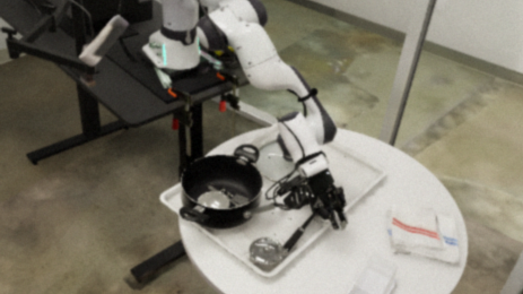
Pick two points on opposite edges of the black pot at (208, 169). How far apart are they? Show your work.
Actual span ≈ 25.1 cm
Edge pixels: (180, 186), (263, 186)
Apparent span = 263 - 180 = 83 px
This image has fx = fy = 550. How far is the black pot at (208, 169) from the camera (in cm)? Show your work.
Distance from the camera = focal length * actual span / apparent span = 550 * 25.1 / 83 = 166.3 cm
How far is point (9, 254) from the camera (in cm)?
231.7
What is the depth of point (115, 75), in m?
1.941
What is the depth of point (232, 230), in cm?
161.6
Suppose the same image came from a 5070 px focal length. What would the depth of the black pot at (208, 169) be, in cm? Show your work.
Distance from the camera = focal length * actual span / apparent span = 5070 * 25.1 / 83 = 1533.2 cm
